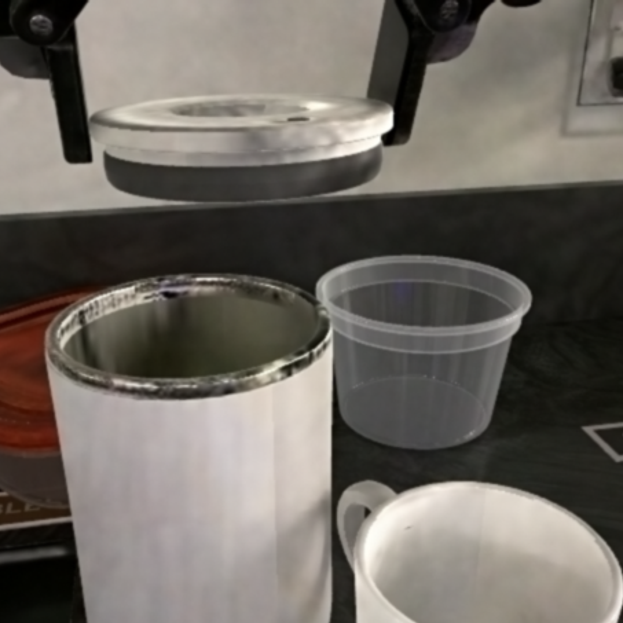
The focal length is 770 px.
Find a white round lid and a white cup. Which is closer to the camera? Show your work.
White round lid: at (277, 129), depth ≈ 17.4 cm
White cup: at (226, 471), depth ≈ 22.4 cm
Comparison: 17.4 < 22.4
Closer to the camera: white round lid
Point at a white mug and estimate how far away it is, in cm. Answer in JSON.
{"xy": [469, 579], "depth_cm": 25.4}
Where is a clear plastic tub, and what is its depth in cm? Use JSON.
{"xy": [432, 367], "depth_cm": 38.7}
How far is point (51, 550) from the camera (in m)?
0.354
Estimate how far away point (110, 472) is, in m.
0.227
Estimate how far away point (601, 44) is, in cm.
50.1
